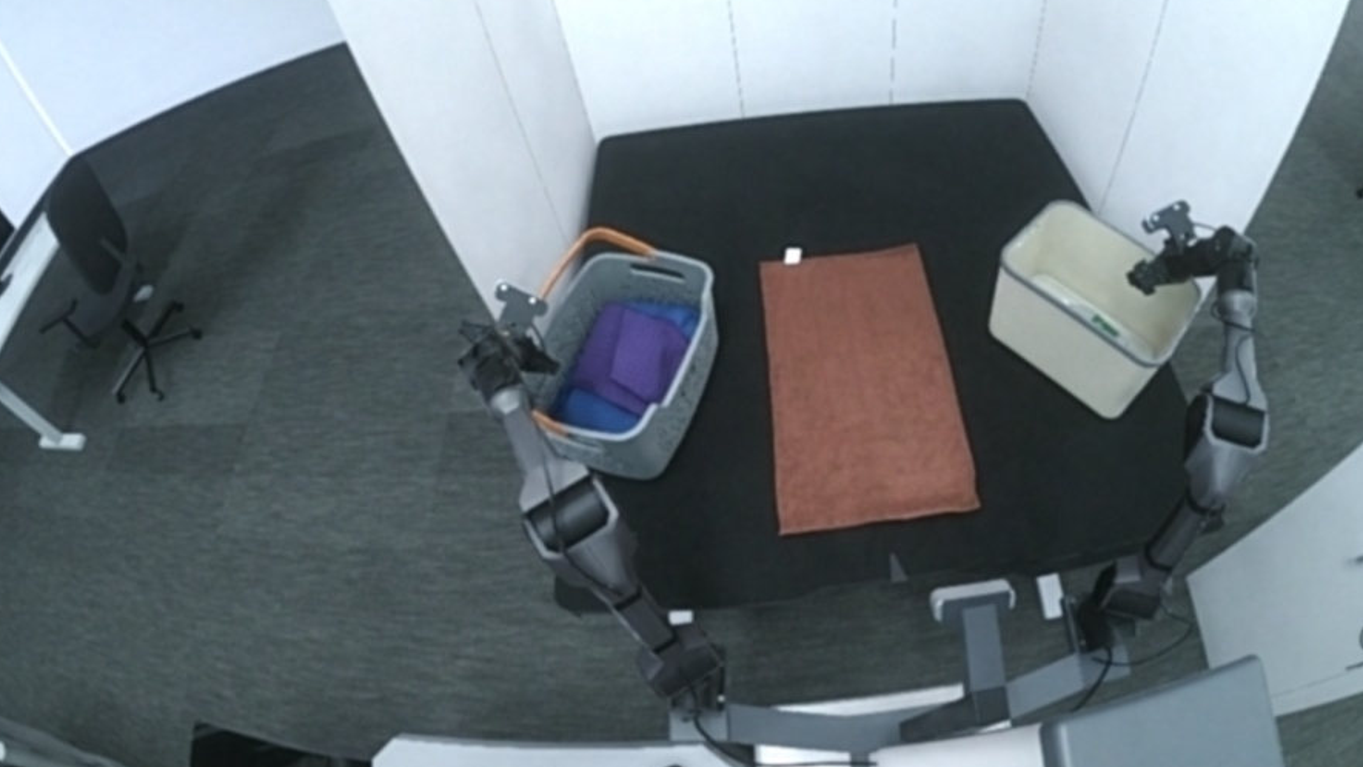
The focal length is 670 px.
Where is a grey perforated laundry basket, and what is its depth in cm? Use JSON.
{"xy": [627, 453], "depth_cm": 102.2}
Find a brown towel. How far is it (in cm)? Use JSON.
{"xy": [875, 450], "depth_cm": 111.2}
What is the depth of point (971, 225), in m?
1.416
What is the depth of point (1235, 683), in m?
0.190
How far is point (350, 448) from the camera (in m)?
2.094
